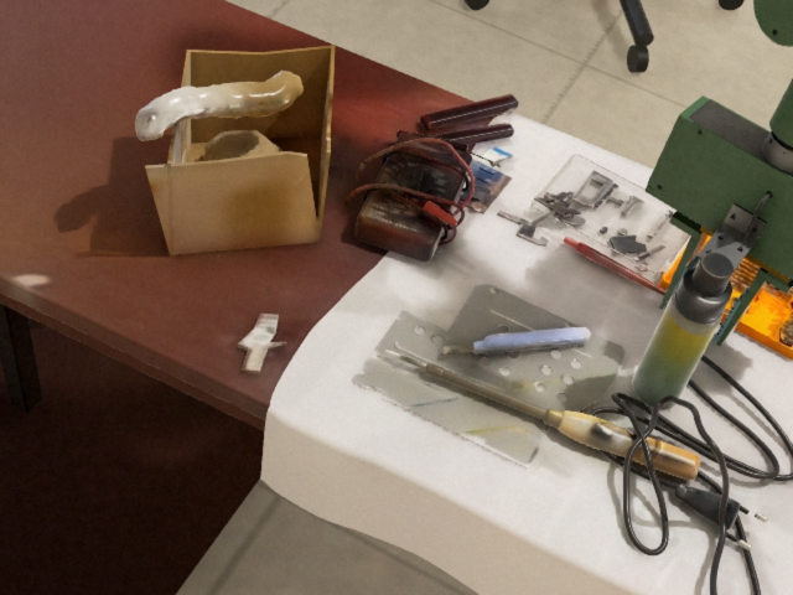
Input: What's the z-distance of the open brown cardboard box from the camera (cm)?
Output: 83.2 cm
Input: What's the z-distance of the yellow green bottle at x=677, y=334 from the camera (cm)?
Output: 79.3 cm
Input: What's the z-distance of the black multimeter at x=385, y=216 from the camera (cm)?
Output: 91.6 cm
